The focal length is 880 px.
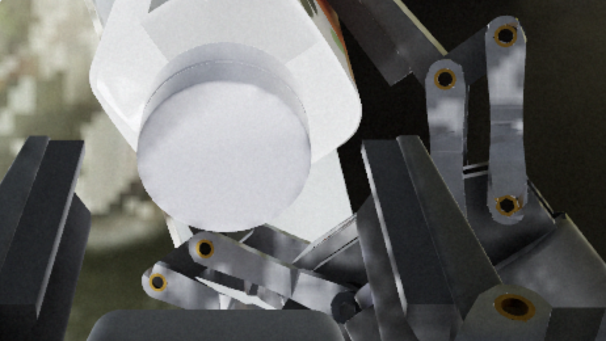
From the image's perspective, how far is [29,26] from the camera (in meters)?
0.590

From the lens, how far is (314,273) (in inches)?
10.57

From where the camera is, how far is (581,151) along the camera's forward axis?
0.778 metres

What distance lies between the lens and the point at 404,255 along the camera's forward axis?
0.155 m

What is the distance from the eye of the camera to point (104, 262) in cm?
65.3

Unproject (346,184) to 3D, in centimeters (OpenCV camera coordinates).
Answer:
(3.9, 1.2, 81.6)

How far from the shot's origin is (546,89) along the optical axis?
877mm

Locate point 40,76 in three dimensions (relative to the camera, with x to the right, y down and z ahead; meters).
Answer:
(-0.187, -0.066, 0.610)

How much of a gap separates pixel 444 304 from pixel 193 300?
5.70 inches

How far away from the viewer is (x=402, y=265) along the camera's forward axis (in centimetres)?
15.2

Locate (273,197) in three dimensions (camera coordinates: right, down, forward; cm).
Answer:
(-0.7, 0.6, 20.6)

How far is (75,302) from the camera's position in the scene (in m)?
0.623

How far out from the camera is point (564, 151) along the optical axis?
78.4 centimetres
